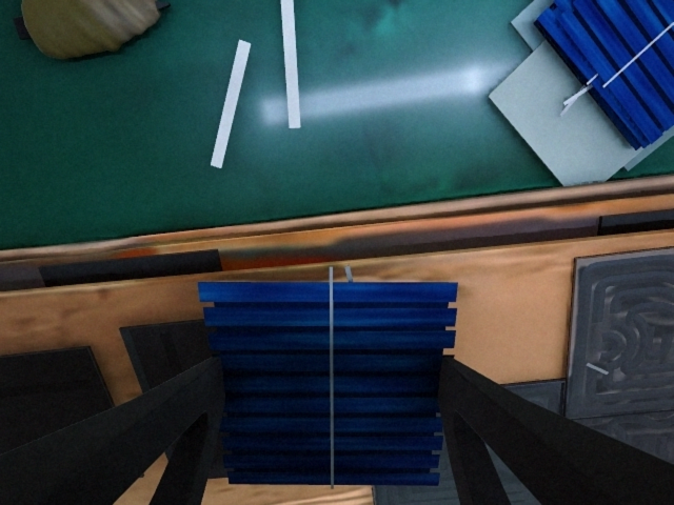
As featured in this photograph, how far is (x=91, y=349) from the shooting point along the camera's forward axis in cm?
15.7

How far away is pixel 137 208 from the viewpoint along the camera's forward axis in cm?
19.5

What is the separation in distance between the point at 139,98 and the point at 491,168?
160 mm

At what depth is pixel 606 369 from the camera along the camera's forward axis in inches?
6.08

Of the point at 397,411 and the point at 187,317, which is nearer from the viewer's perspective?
the point at 397,411

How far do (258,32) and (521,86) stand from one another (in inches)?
4.43

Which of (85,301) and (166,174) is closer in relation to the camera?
(85,301)

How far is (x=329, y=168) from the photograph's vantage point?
0.615ft

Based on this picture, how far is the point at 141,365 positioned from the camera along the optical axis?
158mm

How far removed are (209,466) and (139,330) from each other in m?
0.071

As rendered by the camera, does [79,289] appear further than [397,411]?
Yes

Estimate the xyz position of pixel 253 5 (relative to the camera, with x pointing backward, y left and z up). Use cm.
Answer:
(-16.8, 3.4, 10.2)

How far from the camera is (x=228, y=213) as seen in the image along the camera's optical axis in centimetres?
19.5

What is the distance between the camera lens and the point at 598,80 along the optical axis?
162 millimetres

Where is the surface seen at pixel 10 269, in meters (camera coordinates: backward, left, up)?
(-0.171, 0.138, -0.007)

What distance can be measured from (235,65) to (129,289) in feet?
0.332

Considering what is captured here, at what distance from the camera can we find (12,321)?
0.508 feet
